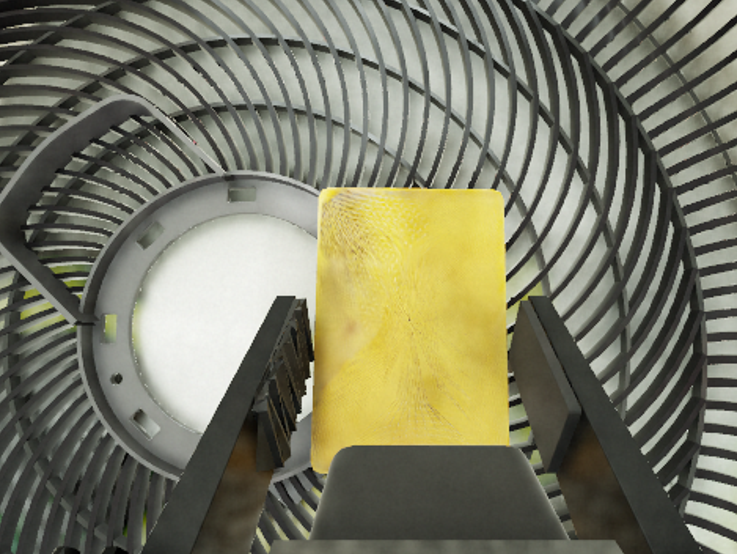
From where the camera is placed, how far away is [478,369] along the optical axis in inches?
5.32

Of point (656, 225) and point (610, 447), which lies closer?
point (610, 447)

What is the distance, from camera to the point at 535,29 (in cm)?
17.8

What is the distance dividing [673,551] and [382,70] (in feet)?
0.63

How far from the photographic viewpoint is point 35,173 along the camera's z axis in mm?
180

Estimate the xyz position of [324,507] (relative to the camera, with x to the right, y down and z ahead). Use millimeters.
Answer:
(-4, 22, 36)

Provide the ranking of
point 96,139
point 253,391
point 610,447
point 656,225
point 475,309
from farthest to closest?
1. point 96,139
2. point 656,225
3. point 475,309
4. point 253,391
5. point 610,447

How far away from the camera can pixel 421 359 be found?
13.7cm

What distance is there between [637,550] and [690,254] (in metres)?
0.15

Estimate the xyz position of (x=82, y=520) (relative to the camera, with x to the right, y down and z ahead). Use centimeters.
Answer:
(-11.5, 10.0, 16.5)

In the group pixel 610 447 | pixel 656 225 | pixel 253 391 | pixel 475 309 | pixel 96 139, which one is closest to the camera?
pixel 610 447

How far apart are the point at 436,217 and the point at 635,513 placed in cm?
10.6

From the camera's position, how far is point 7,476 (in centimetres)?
17.2

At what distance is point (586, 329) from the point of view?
15.4 centimetres

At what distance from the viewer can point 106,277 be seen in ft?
0.59

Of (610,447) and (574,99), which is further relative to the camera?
(574,99)

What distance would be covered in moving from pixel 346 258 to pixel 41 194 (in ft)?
0.48

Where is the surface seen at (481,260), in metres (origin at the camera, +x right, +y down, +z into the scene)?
(0.044, -0.006, 0.140)

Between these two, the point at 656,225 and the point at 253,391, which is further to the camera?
the point at 656,225

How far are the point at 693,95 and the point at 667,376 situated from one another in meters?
0.13

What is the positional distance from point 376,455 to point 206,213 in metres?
0.16

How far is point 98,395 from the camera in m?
0.17

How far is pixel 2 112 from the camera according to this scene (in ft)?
0.64
